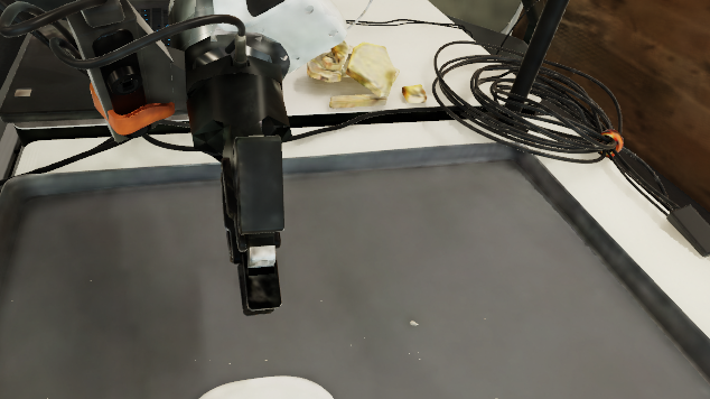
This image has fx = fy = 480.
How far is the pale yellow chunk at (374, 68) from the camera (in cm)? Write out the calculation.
Actual size ≈ 6.8 cm
Opposite edges: (349, 60), (393, 75)
Size in pixels = sqrt((393 - 349)^2 + (75 - 60)^2) = 46 px
Distance = focal length * actual size / size in pixels = 480 * 6.8 / 46 = 71.0 cm
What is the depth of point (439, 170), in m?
0.607
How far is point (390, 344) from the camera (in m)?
0.412
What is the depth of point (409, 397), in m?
0.378
